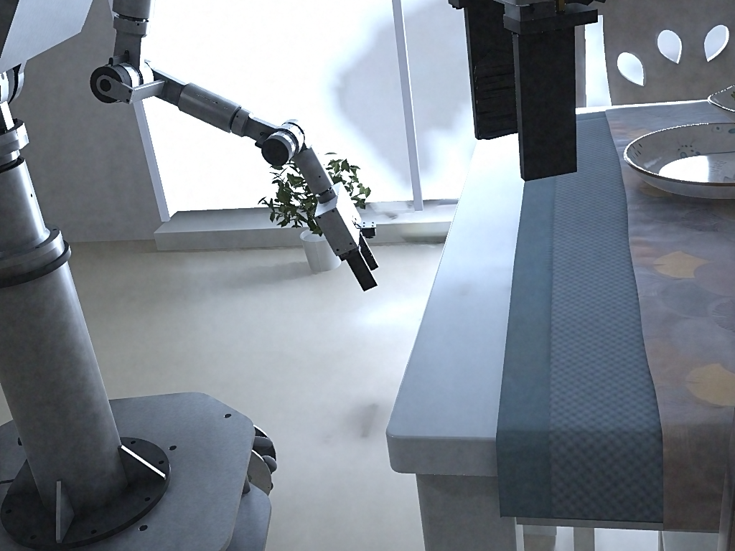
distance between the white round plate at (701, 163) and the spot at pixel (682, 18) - 45.5 centimeters
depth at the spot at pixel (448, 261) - 85.6 centimeters
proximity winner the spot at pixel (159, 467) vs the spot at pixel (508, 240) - The spot at pixel (508, 240)
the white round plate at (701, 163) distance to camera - 98.2 centimeters
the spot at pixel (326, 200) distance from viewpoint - 154.7 centimeters
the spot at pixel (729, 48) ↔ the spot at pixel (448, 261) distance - 74.4 centimeters
